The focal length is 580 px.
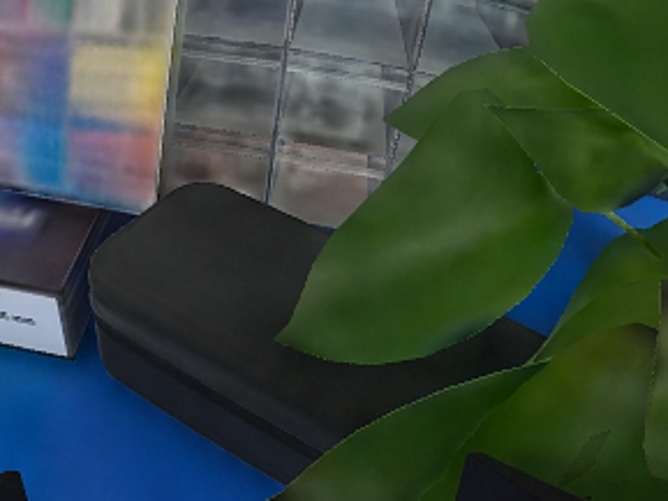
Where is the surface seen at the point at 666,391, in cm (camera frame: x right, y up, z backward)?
(6.4, -2.6, -9.7)

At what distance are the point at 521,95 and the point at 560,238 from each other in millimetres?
69

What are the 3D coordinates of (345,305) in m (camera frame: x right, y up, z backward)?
(0.004, -0.017, -0.177)

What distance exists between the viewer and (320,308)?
7.19 inches

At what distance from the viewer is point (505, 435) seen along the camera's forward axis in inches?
5.10

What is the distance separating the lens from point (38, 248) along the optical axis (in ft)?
0.814

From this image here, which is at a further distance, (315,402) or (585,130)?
(315,402)

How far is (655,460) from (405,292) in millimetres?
88

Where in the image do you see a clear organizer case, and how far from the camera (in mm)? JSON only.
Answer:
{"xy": [70, 114], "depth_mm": 250}

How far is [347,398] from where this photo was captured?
0.654 feet

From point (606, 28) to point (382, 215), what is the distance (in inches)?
3.20

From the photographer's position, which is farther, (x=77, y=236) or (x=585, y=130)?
(x=77, y=236)

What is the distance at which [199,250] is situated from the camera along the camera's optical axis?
241 millimetres

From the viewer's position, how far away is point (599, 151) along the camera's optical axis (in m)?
0.153

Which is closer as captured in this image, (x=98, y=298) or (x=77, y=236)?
(x=98, y=298)

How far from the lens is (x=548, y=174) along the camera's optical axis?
15.2 cm

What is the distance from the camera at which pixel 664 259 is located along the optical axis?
0.193m

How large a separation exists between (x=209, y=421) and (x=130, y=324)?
0.175 feet
